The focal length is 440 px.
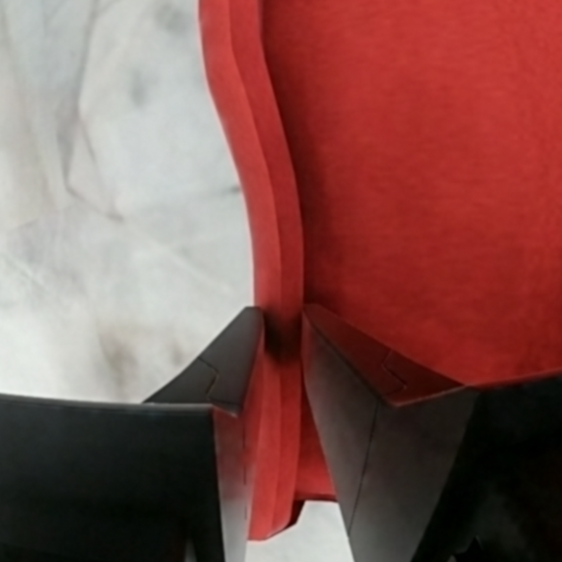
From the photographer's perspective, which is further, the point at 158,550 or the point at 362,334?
the point at 362,334

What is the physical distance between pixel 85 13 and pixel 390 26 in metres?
0.271

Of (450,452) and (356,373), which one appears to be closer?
(450,452)

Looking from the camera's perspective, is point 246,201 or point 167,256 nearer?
point 246,201

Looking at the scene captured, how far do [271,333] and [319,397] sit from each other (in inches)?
0.90

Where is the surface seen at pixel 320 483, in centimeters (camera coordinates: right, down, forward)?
(1.5, 7.2, 14.5)

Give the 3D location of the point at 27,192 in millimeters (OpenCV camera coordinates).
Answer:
(-199, -66, 302)

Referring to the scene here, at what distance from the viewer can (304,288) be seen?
0.411ft

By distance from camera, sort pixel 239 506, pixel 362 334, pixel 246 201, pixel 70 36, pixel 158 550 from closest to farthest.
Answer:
pixel 158 550 < pixel 239 506 < pixel 362 334 < pixel 246 201 < pixel 70 36

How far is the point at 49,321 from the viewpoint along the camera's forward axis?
31.4cm

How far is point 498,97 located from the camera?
89 mm

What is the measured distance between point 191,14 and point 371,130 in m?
0.196

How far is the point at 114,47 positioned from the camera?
0.255 m

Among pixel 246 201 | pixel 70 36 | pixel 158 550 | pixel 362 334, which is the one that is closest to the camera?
pixel 158 550

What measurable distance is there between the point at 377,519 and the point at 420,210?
7.3cm

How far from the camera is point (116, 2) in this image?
9.80 inches

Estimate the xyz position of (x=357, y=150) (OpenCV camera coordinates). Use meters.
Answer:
(0.020, -0.034, 0.110)

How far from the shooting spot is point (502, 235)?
0.319 ft

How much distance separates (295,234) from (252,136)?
2.5cm

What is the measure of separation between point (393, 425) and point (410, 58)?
84 millimetres

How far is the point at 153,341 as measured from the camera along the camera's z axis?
282mm

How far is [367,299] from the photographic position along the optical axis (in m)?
0.118

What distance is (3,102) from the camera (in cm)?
29.9
